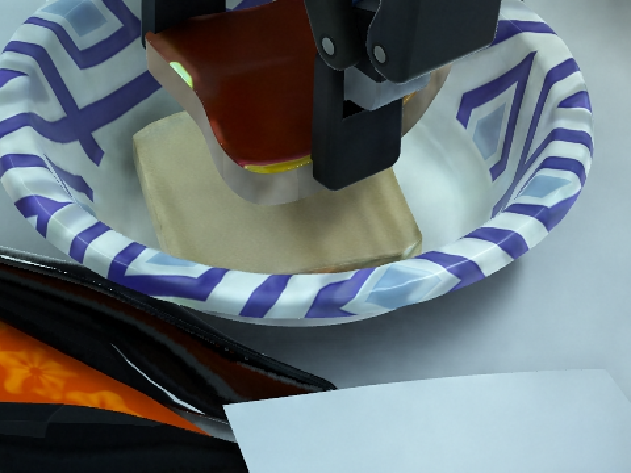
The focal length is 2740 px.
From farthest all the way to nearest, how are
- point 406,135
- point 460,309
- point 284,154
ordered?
point 406,135
point 460,309
point 284,154

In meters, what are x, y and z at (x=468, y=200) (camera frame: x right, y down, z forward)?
(0.039, -0.009, 0.702)

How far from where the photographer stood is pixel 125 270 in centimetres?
62.7

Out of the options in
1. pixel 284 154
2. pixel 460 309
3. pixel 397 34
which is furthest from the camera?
pixel 460 309

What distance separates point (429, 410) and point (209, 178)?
0.385 ft

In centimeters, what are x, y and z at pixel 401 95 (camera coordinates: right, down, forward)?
(1.9, -3.2, 61.2)

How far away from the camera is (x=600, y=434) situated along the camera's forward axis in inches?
24.08

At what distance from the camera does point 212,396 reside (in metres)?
0.64

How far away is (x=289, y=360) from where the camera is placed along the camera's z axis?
661 mm

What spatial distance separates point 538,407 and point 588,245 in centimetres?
9.1

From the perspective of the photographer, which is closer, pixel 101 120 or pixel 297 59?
pixel 297 59

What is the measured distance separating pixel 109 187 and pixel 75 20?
0.144ft

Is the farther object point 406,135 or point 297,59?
point 406,135

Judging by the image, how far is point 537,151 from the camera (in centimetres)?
67.4

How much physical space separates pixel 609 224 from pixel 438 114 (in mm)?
55

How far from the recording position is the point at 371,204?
0.69 m

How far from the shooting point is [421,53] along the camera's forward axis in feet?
1.92

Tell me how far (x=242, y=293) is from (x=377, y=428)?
4.8cm

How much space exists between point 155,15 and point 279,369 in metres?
0.10

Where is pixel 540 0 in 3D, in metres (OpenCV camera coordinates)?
(0.064, -0.067, 0.776)

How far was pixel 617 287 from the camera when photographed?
2.244 ft

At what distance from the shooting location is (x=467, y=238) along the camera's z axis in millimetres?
636

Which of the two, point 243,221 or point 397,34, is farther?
point 243,221
